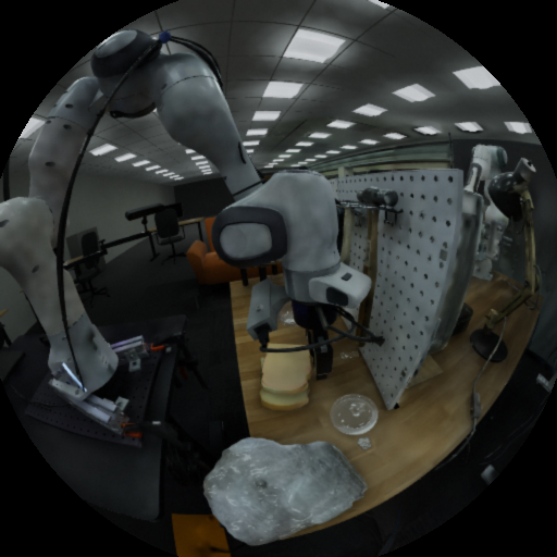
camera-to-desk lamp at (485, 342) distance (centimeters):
35.2
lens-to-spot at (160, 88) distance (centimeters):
16.9
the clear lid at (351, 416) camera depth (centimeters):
28.9
